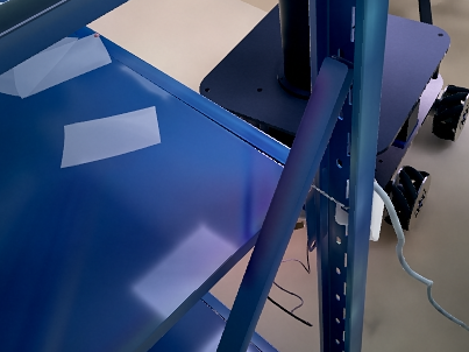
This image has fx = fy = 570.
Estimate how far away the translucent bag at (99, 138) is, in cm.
57.0
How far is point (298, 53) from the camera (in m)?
1.22
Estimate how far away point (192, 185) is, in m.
0.53
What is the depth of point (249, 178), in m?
0.53
